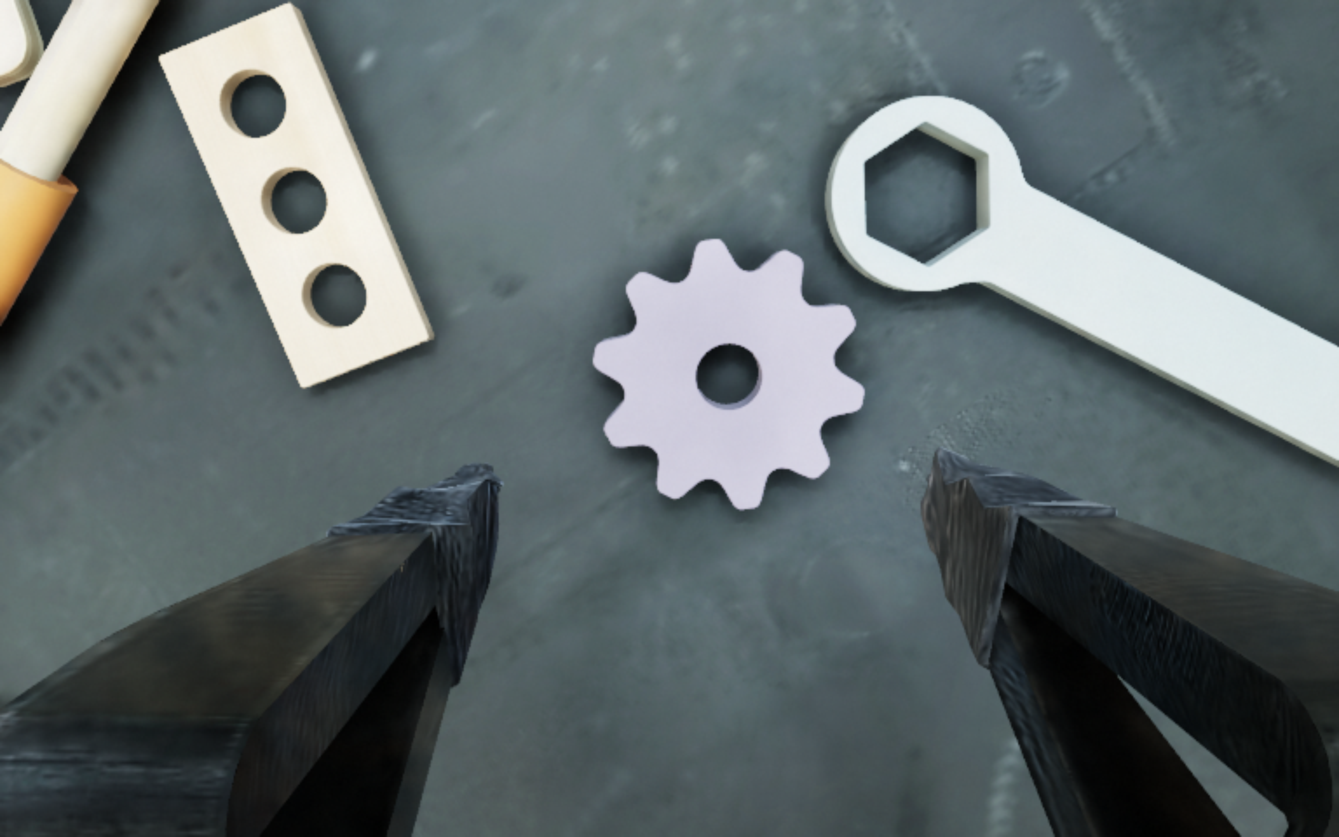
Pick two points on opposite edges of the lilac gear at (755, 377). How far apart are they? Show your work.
Physical size ~ 5.4 cm
Edges: (594, 351), (863, 396)
Size in pixels = sqrt((863 - 594)**2 + (396 - 351)**2) = 273 px
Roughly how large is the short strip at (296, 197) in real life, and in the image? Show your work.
Physical size ~ 7.0 cm
Edges: (226, 28), (365, 364)
Size in pixels = sqrt((365 - 226)**2 + (364 - 28)**2) = 364 px
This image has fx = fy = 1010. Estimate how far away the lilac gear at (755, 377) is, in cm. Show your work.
Distance = focal length * physical size / size in pixels = 1010 * 5.4 / 273 = 20.0 cm
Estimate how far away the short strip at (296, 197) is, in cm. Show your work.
Distance = focal length * physical size / size in pixels = 1010 * 7.0 / 364 = 19.4 cm
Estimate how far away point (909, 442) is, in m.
0.213
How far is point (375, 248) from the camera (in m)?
0.203
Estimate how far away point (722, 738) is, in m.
0.222
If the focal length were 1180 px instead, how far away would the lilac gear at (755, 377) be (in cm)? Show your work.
Distance = focal length * physical size / size in pixels = 1180 * 5.4 / 273 = 23.3 cm
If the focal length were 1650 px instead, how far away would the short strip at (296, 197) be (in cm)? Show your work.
Distance = focal length * physical size / size in pixels = 1650 * 7.0 / 364 = 31.7 cm
